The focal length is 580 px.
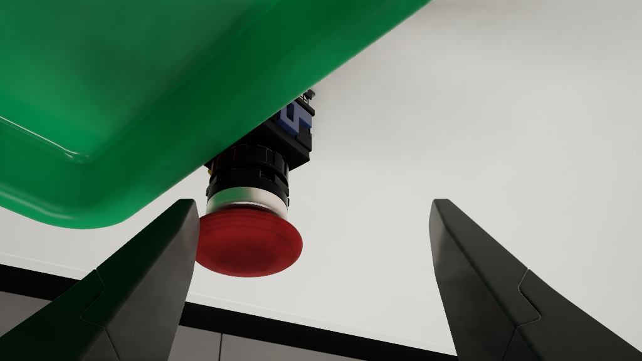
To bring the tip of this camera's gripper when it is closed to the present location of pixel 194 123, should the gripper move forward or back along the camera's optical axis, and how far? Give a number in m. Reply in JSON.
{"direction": "forward", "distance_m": 0.033}

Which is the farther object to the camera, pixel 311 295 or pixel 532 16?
pixel 311 295

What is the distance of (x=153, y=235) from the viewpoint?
0.129 meters

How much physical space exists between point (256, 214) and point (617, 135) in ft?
0.565

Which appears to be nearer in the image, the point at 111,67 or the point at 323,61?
the point at 323,61

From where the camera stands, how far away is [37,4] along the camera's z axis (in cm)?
17.1

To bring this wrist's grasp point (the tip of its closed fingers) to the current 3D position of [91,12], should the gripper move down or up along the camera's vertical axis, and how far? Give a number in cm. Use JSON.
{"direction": "up", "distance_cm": 5.7}

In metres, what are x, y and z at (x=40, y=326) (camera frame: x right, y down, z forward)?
(-0.048, 0.025, 0.099)

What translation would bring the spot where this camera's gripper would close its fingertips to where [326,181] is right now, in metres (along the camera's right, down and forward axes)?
(0.004, -0.007, 0.129)

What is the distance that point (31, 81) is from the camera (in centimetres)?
19.5

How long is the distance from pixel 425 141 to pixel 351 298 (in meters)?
0.156

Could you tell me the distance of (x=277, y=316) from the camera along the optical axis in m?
0.401

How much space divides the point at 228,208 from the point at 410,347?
400 millimetres

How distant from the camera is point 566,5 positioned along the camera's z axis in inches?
7.95

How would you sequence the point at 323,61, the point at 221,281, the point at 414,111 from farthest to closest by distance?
the point at 221,281
the point at 414,111
the point at 323,61

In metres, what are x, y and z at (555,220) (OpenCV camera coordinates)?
(0.124, 0.021, 0.309)

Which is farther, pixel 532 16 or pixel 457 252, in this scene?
pixel 532 16

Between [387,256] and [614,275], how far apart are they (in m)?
0.144

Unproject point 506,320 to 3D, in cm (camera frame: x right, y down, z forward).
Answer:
(3.3, 2.5, 10.3)

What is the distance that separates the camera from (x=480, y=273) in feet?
0.377

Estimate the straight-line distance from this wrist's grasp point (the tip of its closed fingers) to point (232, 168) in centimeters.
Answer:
5.4

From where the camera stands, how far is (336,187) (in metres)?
0.284

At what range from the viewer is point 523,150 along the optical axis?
0.863ft

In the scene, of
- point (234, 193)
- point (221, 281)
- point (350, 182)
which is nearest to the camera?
point (234, 193)

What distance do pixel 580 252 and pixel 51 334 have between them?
0.308 metres

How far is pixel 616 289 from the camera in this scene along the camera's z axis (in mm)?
374

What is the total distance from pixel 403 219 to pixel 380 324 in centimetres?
13.5
